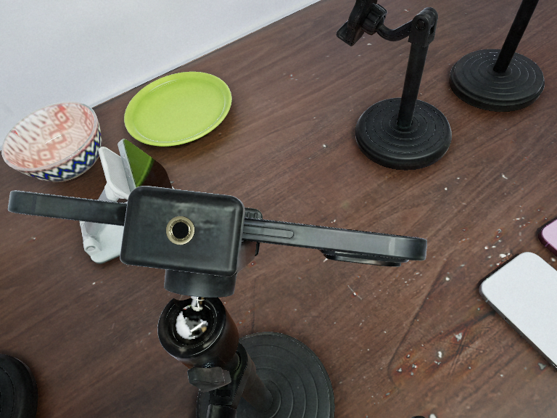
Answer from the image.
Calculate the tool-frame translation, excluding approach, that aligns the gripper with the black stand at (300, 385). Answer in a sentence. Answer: To center the black stand at (300, 385) on the tool axis, the gripper moves 0.024 m right and 0.157 m down.
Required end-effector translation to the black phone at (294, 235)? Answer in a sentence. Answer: The black phone at (294, 235) is 0.008 m right, 0.033 m up and 0.045 m forward.
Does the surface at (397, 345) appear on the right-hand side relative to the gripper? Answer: Yes
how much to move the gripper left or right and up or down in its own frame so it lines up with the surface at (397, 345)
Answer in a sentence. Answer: The sideways and vertical offset from the gripper's axis to the surface at (397, 345) is 0.112 m right and 0.148 m down.
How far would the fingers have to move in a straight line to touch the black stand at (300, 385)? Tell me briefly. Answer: Something like 0.229 m.
